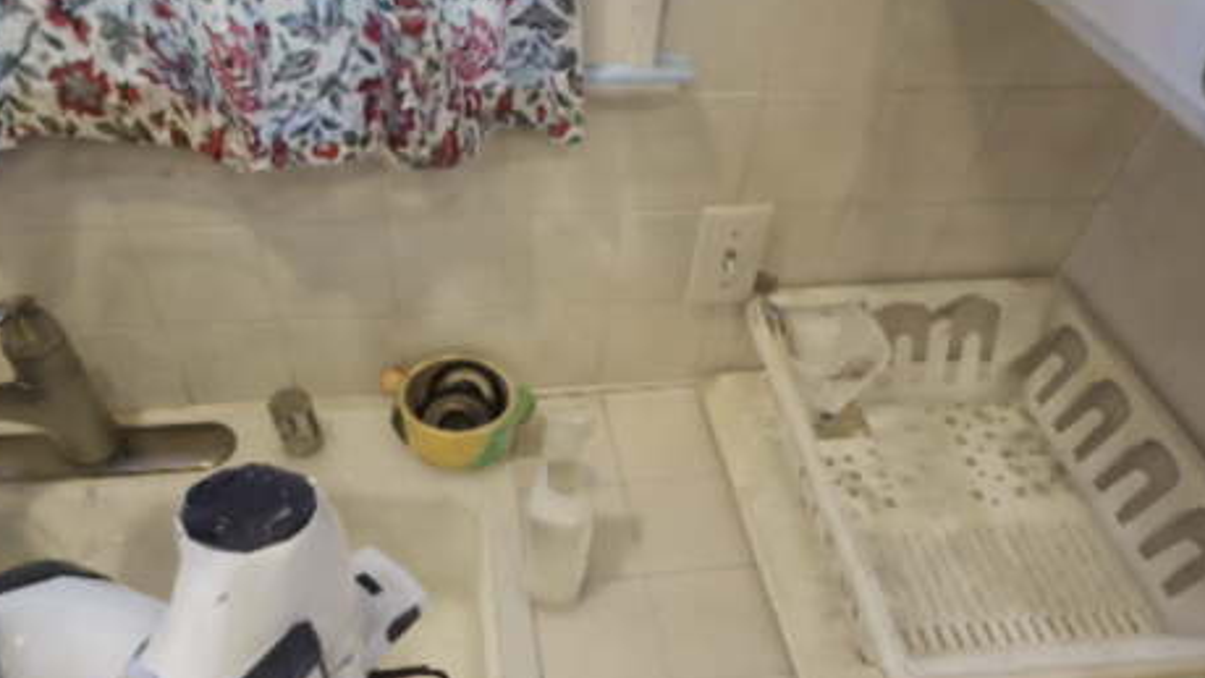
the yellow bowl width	14.3 cm
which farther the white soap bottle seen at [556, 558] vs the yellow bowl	the yellow bowl
